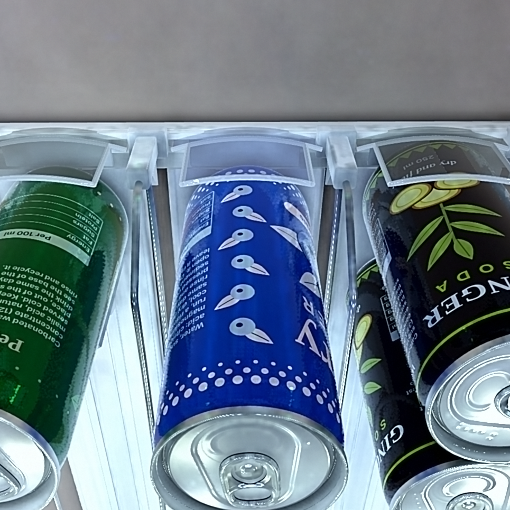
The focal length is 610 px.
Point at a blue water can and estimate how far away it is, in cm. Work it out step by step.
Pixel: (255, 272)
Edges: (166, 346), (332, 364)
Apparent size = √((332 - 166)² + (364 - 346)²) = 167 px
Actual size ≈ 4.9 cm
Distance = focal length · actual size / apparent size = 610 · 4.9 / 167 = 17.9 cm
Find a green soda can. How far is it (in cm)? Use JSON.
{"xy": [9, 331], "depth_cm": 16.6}
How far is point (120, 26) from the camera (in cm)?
22.3
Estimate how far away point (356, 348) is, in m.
0.253
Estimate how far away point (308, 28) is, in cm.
22.3
